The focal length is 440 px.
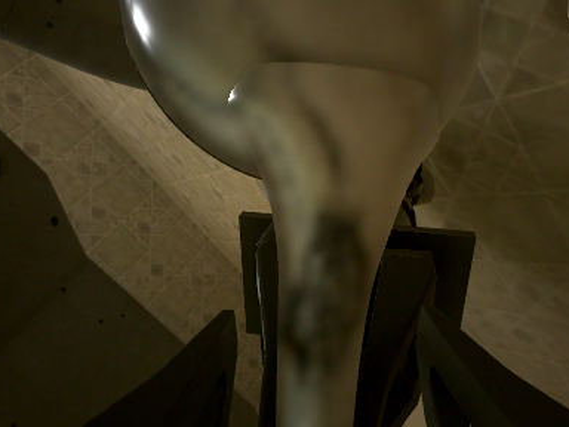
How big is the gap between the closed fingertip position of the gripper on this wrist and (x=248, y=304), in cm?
10.9

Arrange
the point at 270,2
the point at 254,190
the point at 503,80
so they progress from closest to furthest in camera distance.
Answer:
the point at 270,2 < the point at 503,80 < the point at 254,190

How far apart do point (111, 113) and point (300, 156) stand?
1.571m

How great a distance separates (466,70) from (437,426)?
0.276 feet

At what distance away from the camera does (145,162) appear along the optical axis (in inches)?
65.81

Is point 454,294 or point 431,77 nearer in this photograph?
point 431,77

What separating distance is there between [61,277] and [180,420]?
387 mm

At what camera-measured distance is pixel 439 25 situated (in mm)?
97

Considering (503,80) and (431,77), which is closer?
(431,77)

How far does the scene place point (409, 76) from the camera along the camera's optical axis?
0.096 metres

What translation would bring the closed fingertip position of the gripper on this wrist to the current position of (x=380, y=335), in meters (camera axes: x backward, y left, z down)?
(-0.025, -0.020, 0.010)

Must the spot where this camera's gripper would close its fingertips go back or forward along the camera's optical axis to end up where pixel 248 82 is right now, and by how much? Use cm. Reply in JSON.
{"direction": "back", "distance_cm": 2.5}

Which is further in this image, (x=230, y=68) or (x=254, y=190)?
(x=254, y=190)

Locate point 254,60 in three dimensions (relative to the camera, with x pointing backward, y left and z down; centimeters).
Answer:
(-8.9, 0.6, -3.1)

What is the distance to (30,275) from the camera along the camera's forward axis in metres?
0.383

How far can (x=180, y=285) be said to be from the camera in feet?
5.953

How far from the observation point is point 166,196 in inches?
70.72

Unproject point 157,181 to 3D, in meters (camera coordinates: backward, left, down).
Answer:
(-1.756, 0.486, -0.123)

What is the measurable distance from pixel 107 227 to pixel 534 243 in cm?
145.6

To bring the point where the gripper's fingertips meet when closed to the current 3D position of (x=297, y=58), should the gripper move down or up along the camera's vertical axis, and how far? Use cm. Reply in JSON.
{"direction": "up", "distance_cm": 6.1}

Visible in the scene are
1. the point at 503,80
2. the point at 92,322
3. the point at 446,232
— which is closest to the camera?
the point at 446,232

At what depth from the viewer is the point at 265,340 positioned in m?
0.142

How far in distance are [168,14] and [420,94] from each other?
0.055 m

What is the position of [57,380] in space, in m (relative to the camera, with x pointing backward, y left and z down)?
(-0.392, 0.192, 0.141)

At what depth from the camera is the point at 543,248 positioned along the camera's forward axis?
652mm

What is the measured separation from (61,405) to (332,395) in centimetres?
36.3

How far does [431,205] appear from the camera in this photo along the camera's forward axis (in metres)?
0.755
